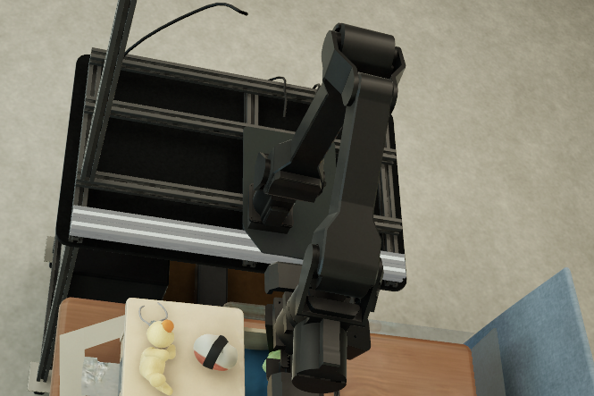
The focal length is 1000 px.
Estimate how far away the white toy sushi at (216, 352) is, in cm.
120.9
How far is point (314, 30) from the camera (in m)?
2.641
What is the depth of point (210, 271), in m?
1.950
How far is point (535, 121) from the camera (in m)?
2.702
